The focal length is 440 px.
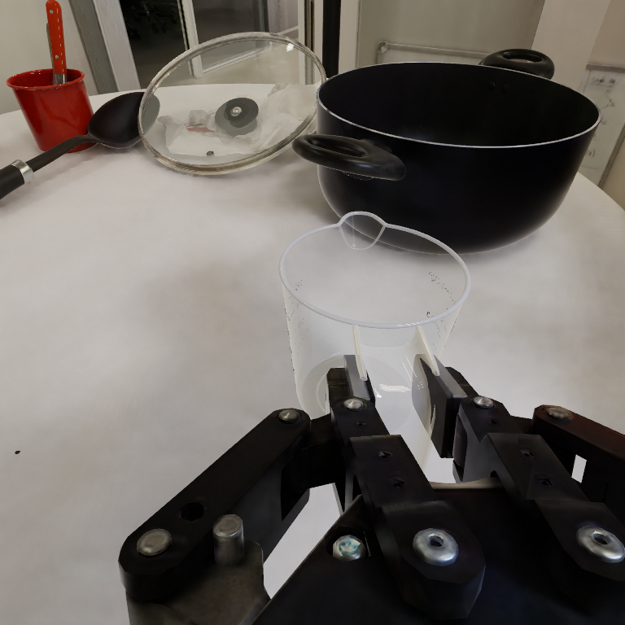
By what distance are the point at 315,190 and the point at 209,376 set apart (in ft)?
0.91

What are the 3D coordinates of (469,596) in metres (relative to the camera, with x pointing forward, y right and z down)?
(0.063, 0.022, 0.040)

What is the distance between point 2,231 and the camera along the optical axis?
1.407 feet

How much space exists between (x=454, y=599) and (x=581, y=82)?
72.58 inches

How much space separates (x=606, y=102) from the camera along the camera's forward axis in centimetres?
146.8

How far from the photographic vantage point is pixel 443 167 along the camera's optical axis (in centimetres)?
32.3

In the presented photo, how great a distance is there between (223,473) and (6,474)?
8.47 inches

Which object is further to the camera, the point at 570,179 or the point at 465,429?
the point at 570,179

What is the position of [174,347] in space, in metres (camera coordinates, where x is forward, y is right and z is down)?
(0.312, -0.098, 0.025)

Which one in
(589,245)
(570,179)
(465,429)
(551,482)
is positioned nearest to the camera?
(551,482)

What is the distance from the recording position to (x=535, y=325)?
329 mm

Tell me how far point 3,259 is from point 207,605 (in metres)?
0.42

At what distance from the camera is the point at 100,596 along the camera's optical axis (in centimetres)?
19.8

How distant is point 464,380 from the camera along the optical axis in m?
0.15

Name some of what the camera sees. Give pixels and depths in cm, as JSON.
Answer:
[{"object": "red-handled utensil", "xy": [53, 10], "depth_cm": 54.7}, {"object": "glass pot lid", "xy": [229, 107], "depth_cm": 58.7}, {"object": "black cooking pot", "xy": [415, 155], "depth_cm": 32.4}, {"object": "red mug", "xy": [56, 110], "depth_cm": 53.2}, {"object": "black cooking spoon", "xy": [116, 133], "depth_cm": 59.6}]

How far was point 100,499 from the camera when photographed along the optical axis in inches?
9.10

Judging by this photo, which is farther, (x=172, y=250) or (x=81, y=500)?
(x=172, y=250)

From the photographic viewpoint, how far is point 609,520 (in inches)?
2.88
